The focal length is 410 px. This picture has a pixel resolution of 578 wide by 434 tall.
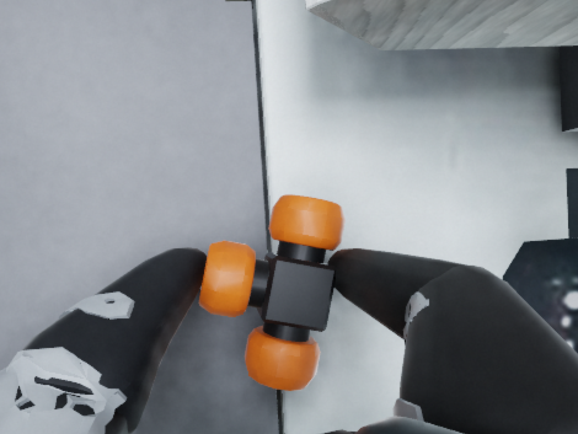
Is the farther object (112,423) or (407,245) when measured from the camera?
(407,245)

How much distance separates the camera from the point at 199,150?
0.402ft

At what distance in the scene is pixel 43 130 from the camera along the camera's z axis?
115mm

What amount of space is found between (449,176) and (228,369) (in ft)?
0.306

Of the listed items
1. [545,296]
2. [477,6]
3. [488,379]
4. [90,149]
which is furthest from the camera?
[545,296]

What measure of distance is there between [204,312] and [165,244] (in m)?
0.024

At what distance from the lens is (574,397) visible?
0.120 ft

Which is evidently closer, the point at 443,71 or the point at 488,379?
the point at 488,379

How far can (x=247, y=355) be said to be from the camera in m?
0.098

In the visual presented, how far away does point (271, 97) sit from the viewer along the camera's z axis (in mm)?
127

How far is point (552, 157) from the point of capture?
14.3 cm

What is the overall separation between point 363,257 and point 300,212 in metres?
0.018

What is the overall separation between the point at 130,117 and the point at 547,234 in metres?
0.139

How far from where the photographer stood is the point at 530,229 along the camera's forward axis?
0.141 meters

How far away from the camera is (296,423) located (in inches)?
4.99

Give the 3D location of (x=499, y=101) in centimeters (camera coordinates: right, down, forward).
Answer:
(6.8, -3.7, 14.0)

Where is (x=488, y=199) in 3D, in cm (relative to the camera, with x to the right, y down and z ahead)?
(6.4, -0.5, 13.9)
